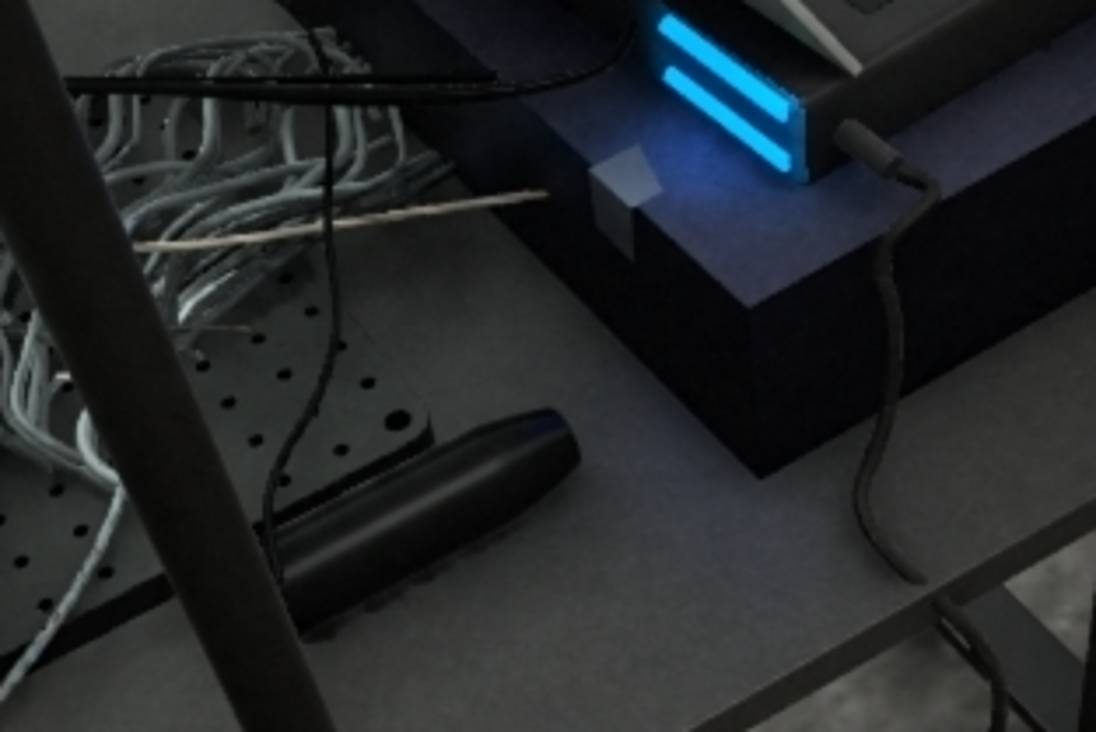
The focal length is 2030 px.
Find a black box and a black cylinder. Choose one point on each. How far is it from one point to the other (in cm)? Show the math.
Black box: pixel (1048, 201), depth ≈ 75.0 cm
Black cylinder: pixel (495, 488), depth ≈ 74.3 cm
Difference across the image ≈ 23.0 cm
Depth difference = 75.0 − 74.3 = 0.7 cm
Total distance = √(difference across the image² + depth difference²) = √(23.0² + 0.7²) = 23.0 cm
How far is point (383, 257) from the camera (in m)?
0.88
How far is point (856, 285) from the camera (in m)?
0.72
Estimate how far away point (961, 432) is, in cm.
76.6
